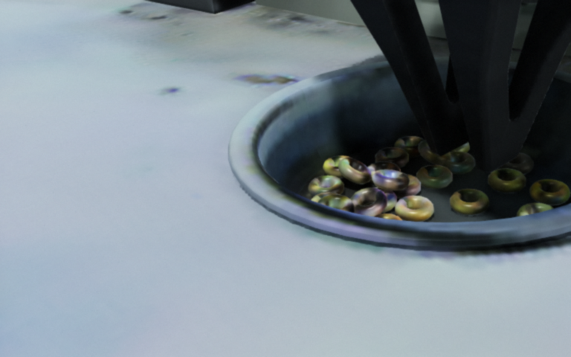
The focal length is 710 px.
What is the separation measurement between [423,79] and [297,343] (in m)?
0.090

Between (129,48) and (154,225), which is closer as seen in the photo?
(154,225)

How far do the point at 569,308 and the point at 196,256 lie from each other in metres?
0.078

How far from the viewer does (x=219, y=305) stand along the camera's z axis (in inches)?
5.64

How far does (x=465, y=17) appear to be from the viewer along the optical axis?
0.157 meters

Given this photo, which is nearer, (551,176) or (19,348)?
(19,348)

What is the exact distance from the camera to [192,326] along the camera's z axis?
138 mm

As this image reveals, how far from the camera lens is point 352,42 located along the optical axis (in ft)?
0.941

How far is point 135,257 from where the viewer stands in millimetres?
161

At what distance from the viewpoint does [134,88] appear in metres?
0.260

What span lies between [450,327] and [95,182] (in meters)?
0.108

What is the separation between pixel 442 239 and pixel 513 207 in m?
0.065

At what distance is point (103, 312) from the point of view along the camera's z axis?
14.4cm

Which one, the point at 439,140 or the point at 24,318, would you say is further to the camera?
the point at 439,140

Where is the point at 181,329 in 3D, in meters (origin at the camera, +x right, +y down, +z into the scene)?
(-0.020, 0.029, 0.138)

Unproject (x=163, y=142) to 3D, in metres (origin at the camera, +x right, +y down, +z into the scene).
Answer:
(-0.037, -0.011, 0.216)

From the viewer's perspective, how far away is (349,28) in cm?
30.3
